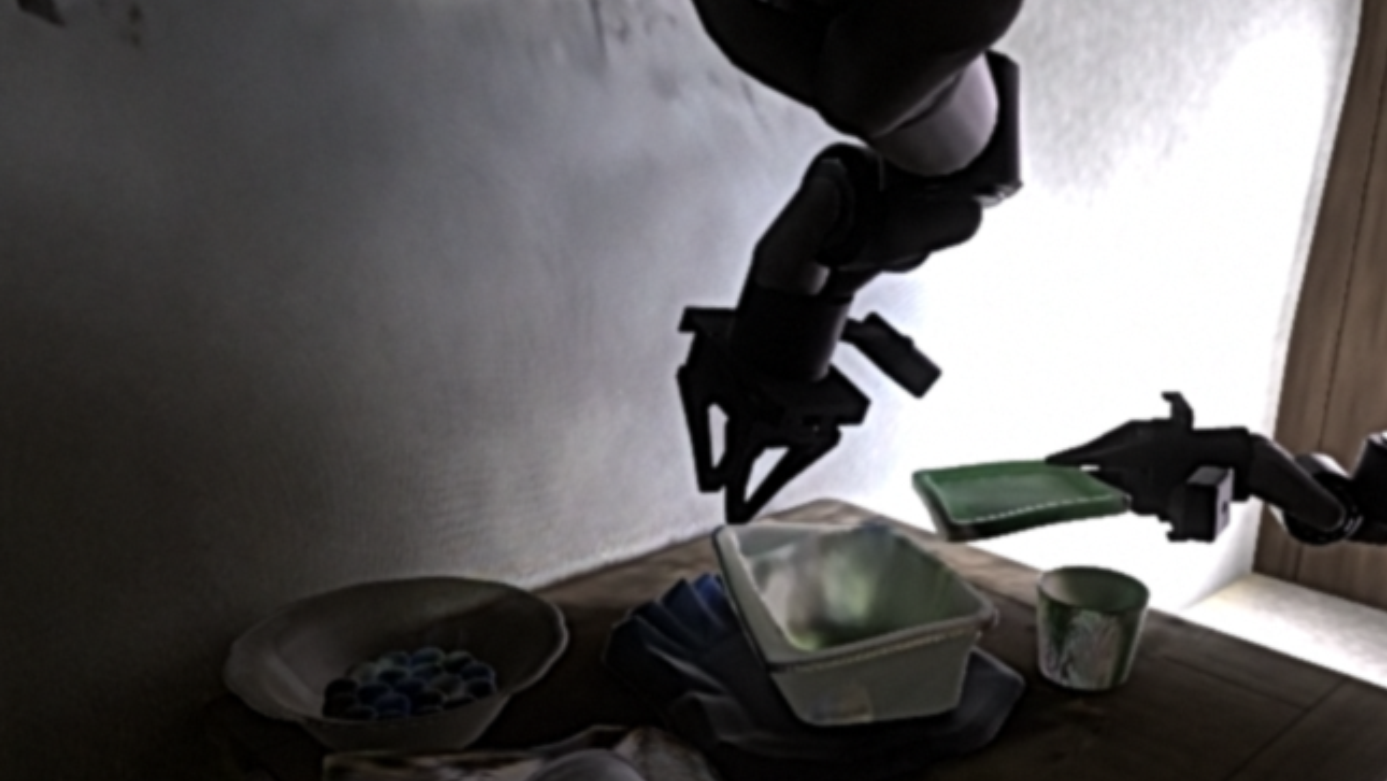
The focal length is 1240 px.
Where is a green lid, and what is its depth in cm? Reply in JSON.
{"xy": [1028, 483], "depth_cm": 91.5}
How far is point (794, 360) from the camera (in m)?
0.64
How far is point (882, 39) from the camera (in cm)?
28.3
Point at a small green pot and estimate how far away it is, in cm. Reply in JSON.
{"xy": [1082, 629], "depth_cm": 84.8}
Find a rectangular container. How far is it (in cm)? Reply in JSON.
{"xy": [902, 646], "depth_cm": 77.0}
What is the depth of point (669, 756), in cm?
66.0
